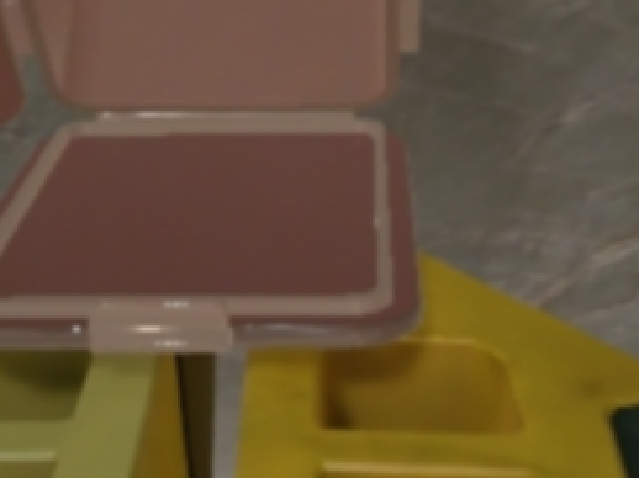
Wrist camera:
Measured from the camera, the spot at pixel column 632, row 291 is nineteen centimetres away.
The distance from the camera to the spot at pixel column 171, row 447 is nine centimetres.
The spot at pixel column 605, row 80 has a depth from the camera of fifteen centimetres.
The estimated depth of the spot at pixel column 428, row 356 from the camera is nine centimetres.
